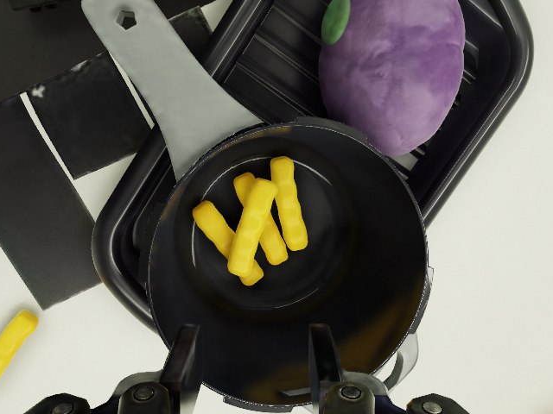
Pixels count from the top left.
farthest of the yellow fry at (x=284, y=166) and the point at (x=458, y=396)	The point at (x=458, y=396).
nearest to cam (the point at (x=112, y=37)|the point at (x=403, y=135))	The point at (x=112, y=37).
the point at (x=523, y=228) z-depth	0.298 m.
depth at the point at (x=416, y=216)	0.185 m.
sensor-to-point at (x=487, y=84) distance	0.254 m.
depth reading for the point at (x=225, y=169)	0.250 m.
